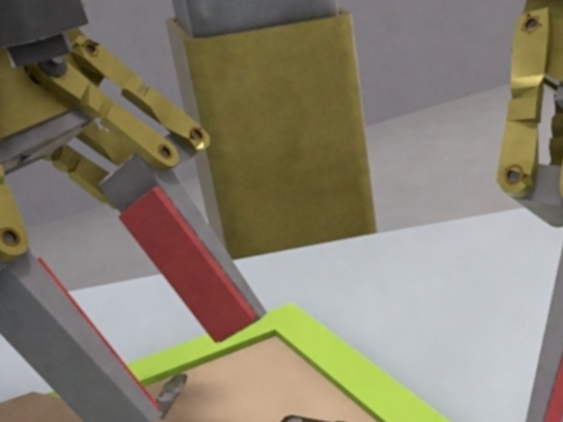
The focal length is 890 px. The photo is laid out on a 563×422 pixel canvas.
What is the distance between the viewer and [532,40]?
24.8 centimetres

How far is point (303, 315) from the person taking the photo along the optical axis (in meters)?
0.427

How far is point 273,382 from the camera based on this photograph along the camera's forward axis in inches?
14.98

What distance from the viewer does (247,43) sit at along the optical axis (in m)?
0.746

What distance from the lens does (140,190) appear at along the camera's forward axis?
1.034 feet

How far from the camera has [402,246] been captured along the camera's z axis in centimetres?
52.2

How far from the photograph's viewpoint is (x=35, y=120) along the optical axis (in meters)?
0.287

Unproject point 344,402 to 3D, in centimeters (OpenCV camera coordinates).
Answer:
(2.5, 7.8, 35.6)

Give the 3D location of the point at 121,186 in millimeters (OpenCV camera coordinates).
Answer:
(-54, -8, 318)

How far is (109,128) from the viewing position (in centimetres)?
30.4

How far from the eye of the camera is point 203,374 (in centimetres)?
39.6

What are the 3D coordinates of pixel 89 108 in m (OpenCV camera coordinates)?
(-0.060, -0.032, 0.299)
